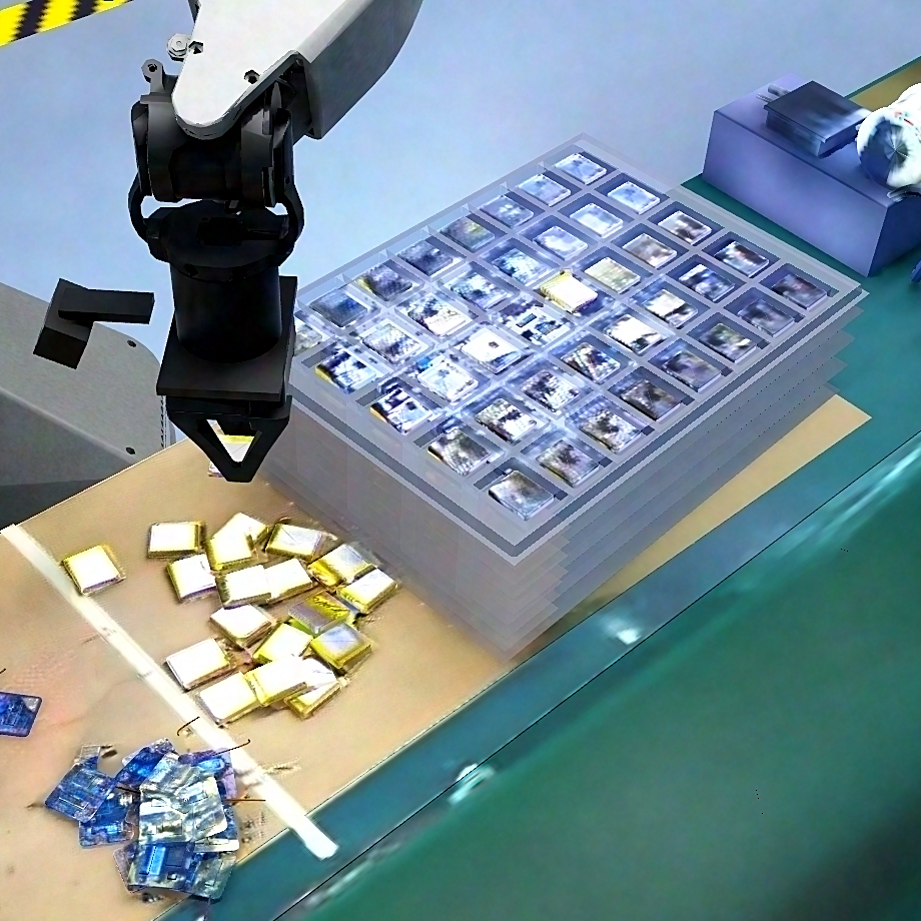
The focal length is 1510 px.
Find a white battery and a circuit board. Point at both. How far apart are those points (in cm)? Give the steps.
White battery: at (243, 552), depth ~ 100.3 cm
Circuit board: at (210, 803), depth ~ 85.3 cm
Offset across the image ~ 13.8 cm
Depth offset = 100.3 - 85.3 = 15.0 cm
Straight-line distance = sqrt(offset across the image**2 + depth offset**2) = sqrt(13.8**2 + 15.0**2) = 20.4 cm
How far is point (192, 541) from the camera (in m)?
1.014
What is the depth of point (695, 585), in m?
1.027
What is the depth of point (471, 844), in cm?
87.7
